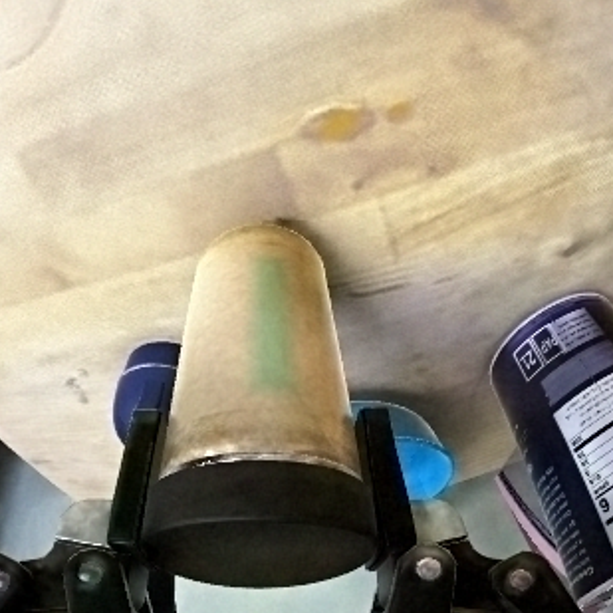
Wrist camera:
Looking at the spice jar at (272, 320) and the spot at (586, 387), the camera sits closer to the spice jar at (272, 320).
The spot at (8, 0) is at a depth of 109 millimeters.
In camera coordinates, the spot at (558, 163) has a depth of 170 millimeters.
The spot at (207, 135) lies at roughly 150 millimeters from the camera.
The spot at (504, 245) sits 194 millimeters from the camera.
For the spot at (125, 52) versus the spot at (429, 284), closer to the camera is the spot at (125, 52).
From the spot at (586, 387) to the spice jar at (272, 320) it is 151 millimeters.
